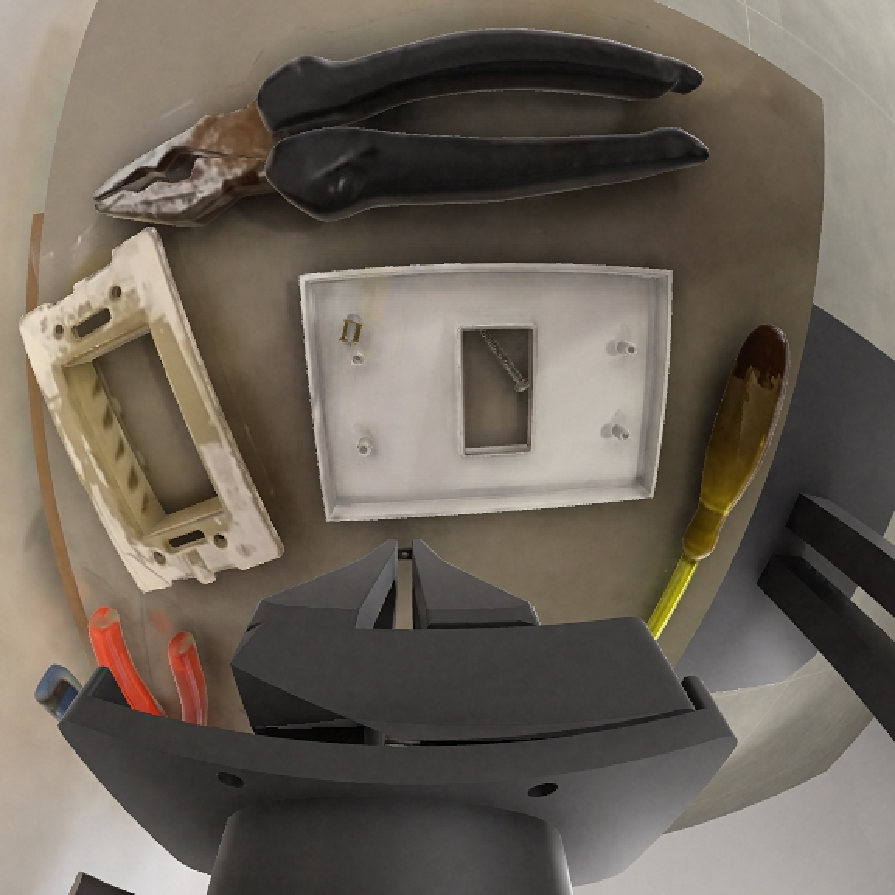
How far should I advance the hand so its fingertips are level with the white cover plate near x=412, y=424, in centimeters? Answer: 1.8 centimetres
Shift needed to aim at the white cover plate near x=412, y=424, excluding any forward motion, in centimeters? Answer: right by 0.2 centimetres / up by 4.1 centimetres
